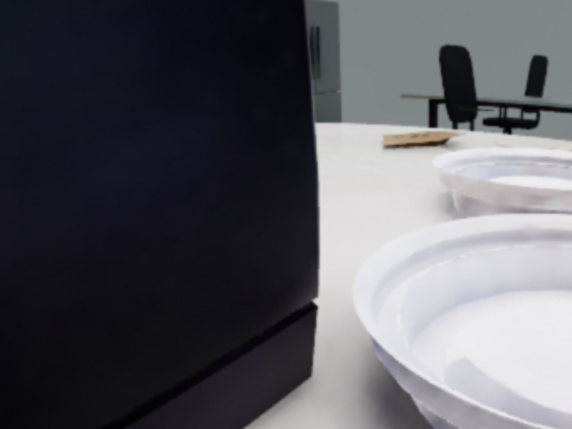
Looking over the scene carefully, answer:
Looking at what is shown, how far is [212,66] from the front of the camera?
0.215ft

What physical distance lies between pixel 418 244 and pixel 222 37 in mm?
68

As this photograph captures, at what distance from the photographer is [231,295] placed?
0.074 meters

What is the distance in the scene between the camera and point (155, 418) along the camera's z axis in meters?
0.066

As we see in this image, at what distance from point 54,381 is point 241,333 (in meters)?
0.030

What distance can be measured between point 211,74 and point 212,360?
39 millimetres

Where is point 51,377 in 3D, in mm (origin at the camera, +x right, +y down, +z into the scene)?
(-27, 17, 54)

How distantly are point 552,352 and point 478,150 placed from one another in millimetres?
160

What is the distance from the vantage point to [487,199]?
0.555 ft

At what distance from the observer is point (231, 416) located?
78mm

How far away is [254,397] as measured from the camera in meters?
0.081

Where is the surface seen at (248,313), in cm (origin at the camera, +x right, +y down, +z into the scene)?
(-0.6, 1.5, 7.7)

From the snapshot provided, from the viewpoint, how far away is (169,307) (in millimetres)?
65

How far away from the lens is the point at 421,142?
0.357m

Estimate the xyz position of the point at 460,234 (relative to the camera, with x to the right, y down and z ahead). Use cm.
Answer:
(4.2, 0.4, 12.1)

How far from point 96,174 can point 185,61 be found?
0.058ft

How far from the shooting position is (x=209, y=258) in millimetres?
70
